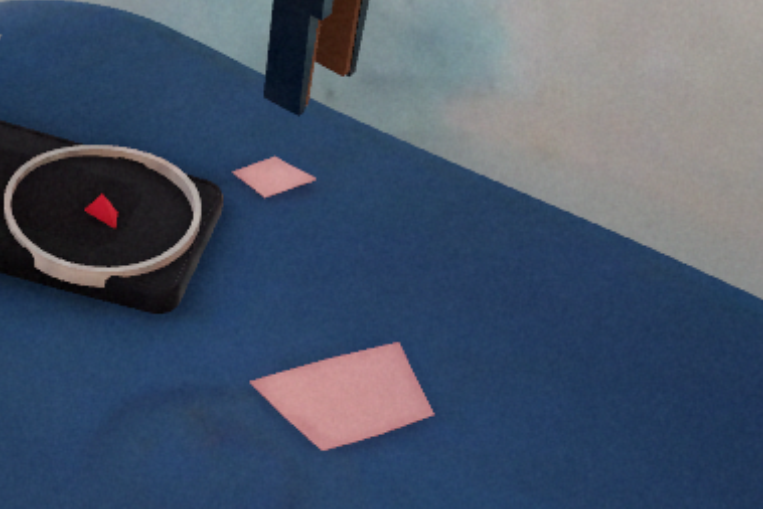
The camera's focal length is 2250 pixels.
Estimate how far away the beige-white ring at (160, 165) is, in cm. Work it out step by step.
Actual span ≈ 8.3 cm
Opposite edges: (4, 216), (200, 216)
Span in the image = 200 - 4 = 196 px
Depth = focal length * actual span / span in the image = 2250 * 8.3 / 196 = 95.3 cm
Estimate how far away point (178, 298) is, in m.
0.930
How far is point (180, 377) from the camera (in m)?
0.902
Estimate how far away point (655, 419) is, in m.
0.892
